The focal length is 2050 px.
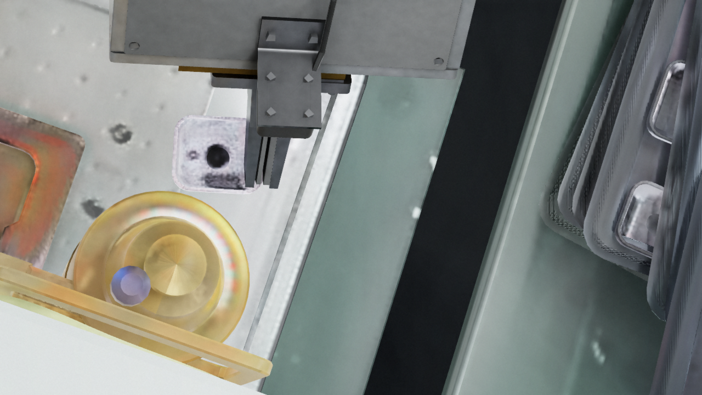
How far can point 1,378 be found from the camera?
0.55 meters

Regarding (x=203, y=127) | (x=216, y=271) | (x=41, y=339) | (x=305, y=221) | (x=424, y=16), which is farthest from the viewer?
(x=305, y=221)

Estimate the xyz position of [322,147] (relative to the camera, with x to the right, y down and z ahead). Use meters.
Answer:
(-0.015, -0.026, 1.060)

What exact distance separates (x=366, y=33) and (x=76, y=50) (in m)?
0.19

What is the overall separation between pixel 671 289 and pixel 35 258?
1.012ft

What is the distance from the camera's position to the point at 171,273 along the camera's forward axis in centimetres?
72.8

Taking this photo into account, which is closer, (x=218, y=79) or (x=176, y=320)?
(x=176, y=320)

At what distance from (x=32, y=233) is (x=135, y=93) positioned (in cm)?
8.8

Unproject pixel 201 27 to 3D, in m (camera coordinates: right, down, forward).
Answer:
(-0.063, -0.071, 0.858)

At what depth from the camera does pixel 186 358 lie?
77.4 centimetres

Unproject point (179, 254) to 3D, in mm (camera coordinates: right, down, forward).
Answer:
(-61, 20, 729)

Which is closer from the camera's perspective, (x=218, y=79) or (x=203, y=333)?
(x=203, y=333)

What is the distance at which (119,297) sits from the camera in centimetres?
71.9

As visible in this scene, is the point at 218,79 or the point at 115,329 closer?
the point at 115,329

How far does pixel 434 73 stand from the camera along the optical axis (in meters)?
0.89

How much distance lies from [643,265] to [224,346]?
1.268ft

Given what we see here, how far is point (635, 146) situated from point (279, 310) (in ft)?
0.65

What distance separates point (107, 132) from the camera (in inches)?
39.27

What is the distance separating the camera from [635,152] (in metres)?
1.04

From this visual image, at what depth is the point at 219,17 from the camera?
2.807ft

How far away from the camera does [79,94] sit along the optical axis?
99.7cm

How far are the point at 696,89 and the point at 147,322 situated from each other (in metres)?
0.42

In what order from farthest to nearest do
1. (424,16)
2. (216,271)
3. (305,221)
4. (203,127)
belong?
1. (305,221)
2. (203,127)
3. (424,16)
4. (216,271)
